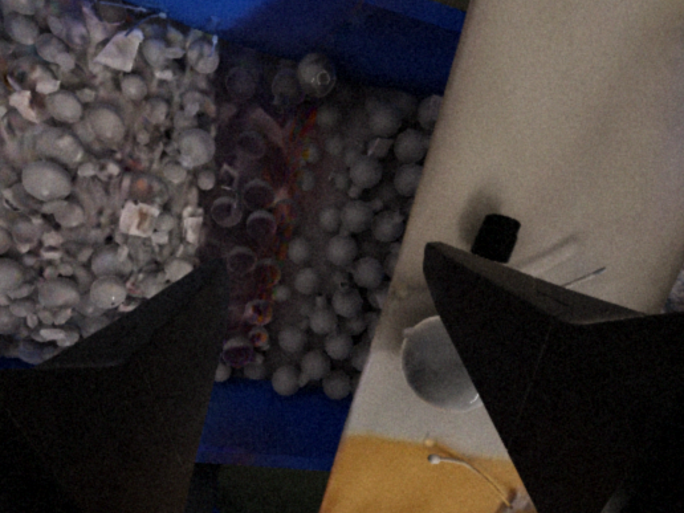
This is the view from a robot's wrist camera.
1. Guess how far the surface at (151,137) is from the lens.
About 34.0 centimetres from the camera.
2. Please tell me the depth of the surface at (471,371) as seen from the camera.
About 9.1 centimetres.
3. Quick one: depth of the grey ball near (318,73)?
Approximately 34.0 centimetres.
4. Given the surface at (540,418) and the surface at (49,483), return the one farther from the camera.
The surface at (540,418) is farther.
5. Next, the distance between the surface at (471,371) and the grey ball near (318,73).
Just about 32.3 centimetres.
